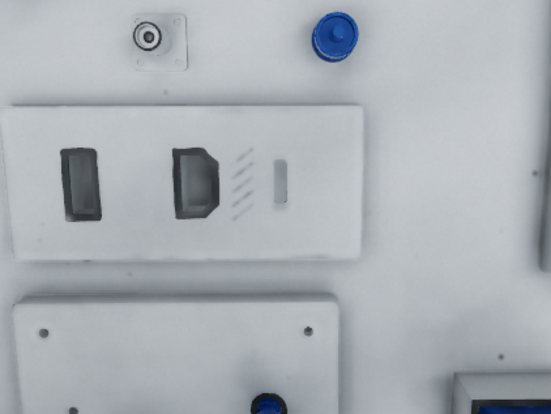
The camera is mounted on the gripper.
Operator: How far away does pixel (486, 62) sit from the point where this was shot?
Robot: About 18.0 centimetres.
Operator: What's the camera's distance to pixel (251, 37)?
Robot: About 18.1 centimetres.
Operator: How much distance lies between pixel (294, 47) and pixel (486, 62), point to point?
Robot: About 6.3 centimetres.
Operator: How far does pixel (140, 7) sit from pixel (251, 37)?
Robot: About 3.7 centimetres.
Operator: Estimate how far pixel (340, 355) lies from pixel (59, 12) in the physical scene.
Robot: About 15.0 centimetres.
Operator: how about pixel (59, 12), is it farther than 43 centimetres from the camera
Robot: No.
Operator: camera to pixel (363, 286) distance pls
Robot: About 19.5 centimetres.
